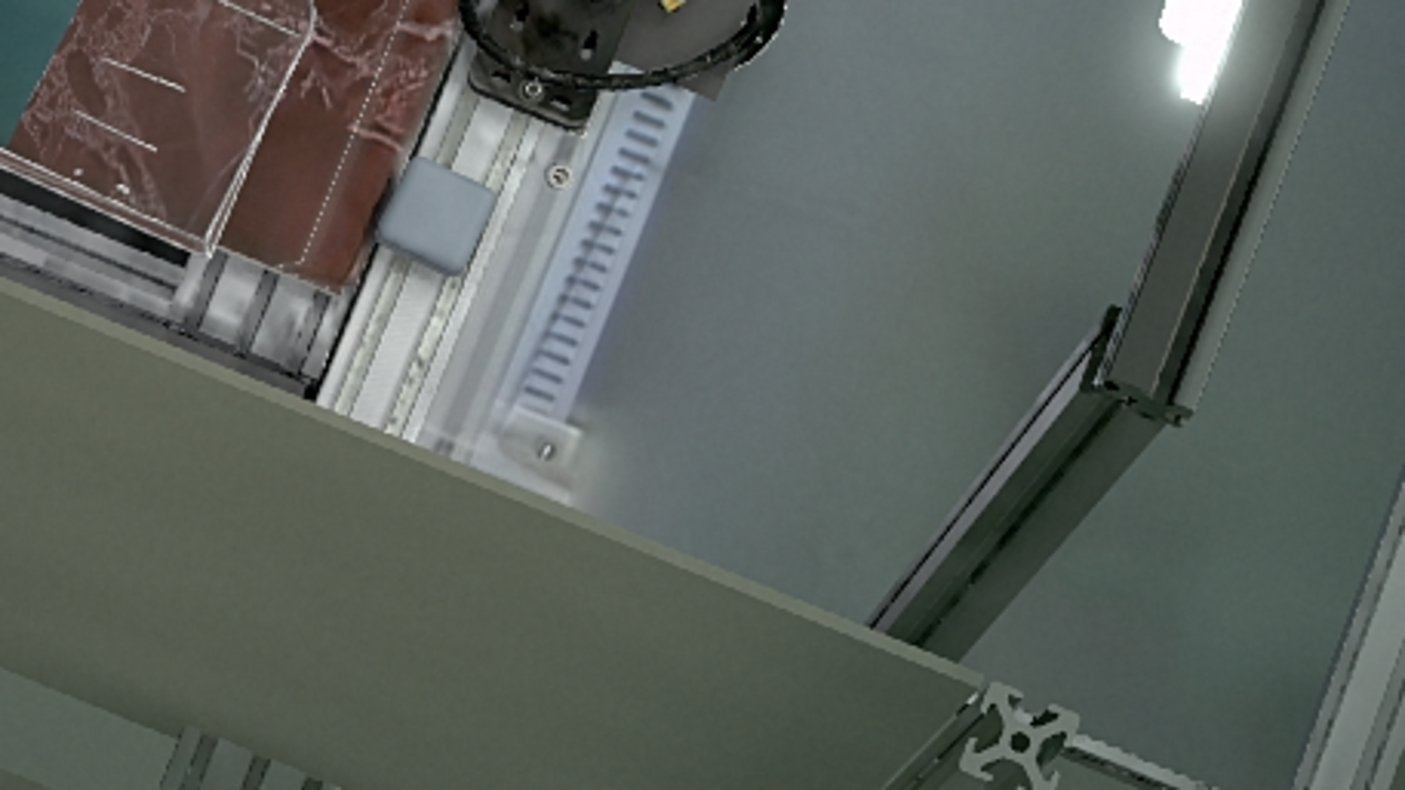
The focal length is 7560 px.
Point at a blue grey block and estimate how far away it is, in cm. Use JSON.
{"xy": [447, 207], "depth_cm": 407.1}
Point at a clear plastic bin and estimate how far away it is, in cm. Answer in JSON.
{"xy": [195, 26], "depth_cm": 376.2}
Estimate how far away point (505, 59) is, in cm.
404.2
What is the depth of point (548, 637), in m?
3.400
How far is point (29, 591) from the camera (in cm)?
382.7
